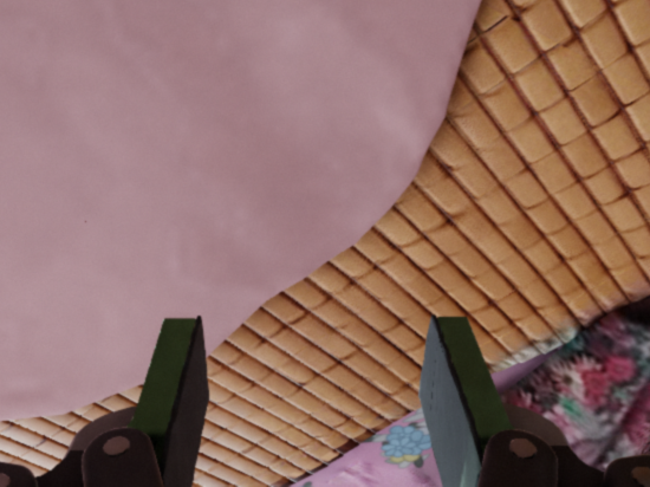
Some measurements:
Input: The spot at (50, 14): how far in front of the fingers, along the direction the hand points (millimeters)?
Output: 209 millimetres
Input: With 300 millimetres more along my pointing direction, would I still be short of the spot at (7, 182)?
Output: nope
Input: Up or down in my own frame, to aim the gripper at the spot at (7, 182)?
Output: down
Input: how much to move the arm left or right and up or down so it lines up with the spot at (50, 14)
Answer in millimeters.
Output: left 132 millimetres, up 54 millimetres
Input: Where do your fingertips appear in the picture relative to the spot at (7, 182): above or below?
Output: below
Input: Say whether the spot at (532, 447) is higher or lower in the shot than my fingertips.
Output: lower
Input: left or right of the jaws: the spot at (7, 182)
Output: left
